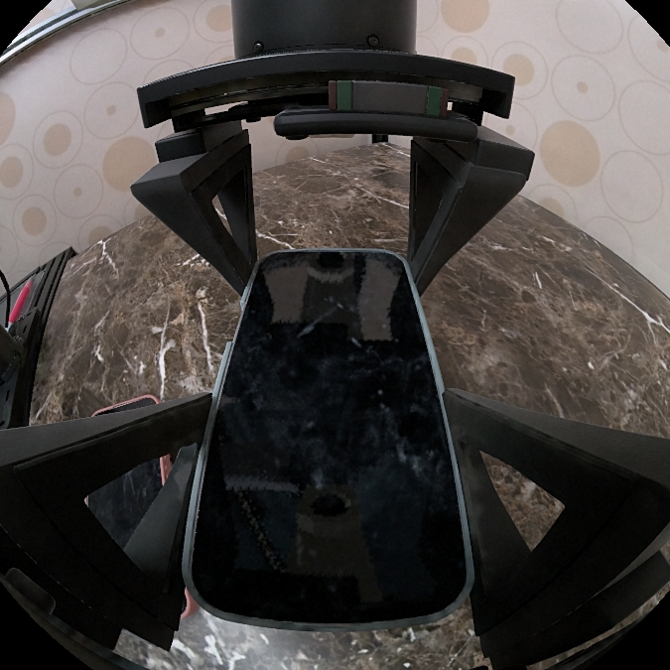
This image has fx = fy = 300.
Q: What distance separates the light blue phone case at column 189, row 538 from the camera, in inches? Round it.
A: 2 in
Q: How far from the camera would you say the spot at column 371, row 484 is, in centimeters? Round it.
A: 7 cm
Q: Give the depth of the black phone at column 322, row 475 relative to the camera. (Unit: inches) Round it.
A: 3 in
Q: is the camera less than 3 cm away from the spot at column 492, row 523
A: No
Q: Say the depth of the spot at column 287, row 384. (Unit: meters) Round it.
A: 0.09 m
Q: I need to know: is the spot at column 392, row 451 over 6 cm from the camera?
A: Yes
